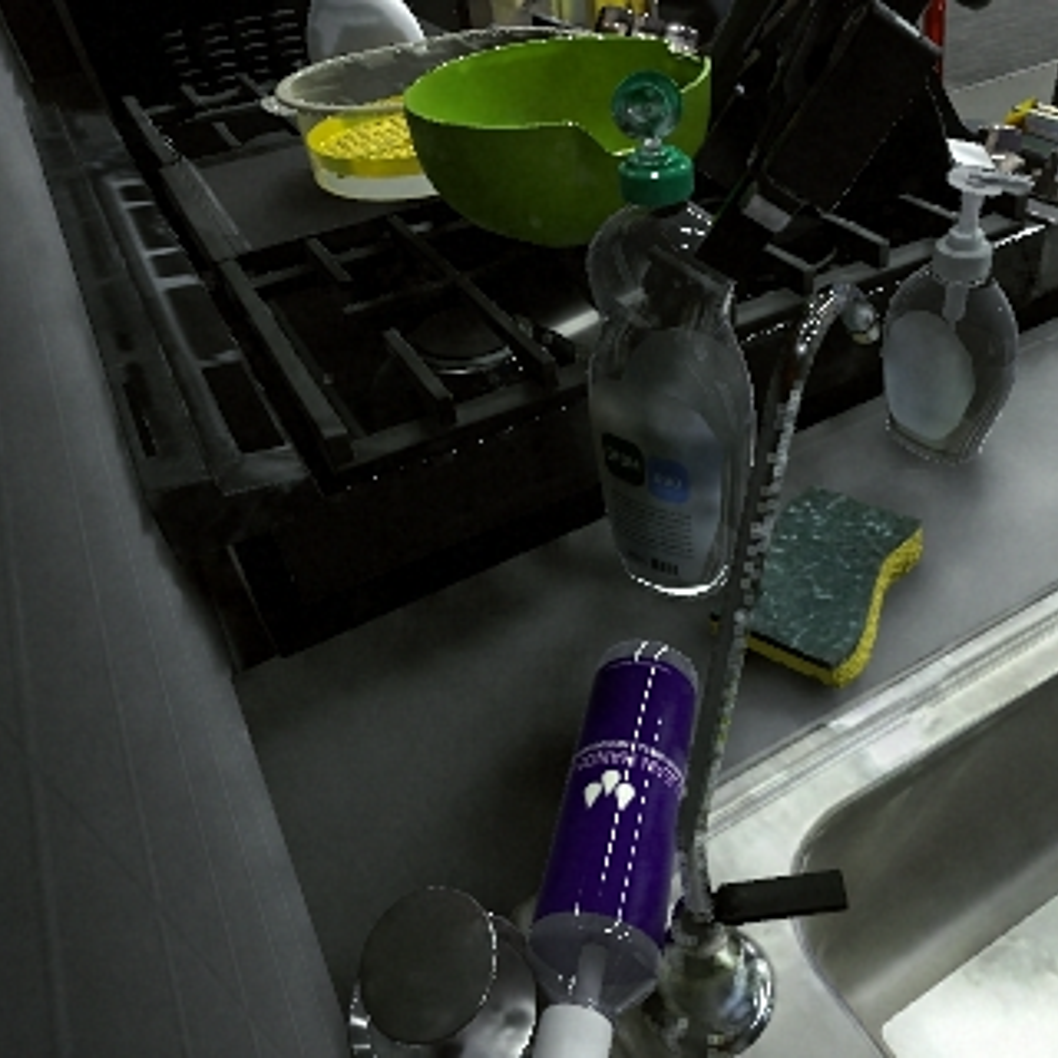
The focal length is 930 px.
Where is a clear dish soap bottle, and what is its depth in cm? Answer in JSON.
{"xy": [643, 285], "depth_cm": 37.8}
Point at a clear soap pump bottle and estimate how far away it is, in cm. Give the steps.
Pixel: (930, 342)
Opposite edges: (882, 362), (1018, 362)
Size in pixels = 1018 - 882 = 136 px
True size: about 7.9 cm
Depth = focal length * true size / size in pixels = 930 * 7.9 / 136 = 54.0 cm
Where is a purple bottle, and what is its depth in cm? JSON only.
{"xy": [649, 689], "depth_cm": 38.9}
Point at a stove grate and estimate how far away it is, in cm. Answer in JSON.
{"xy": [447, 421], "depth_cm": 46.9}
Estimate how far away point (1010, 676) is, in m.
0.44
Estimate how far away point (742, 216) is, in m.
0.34
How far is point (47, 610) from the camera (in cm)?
19.1
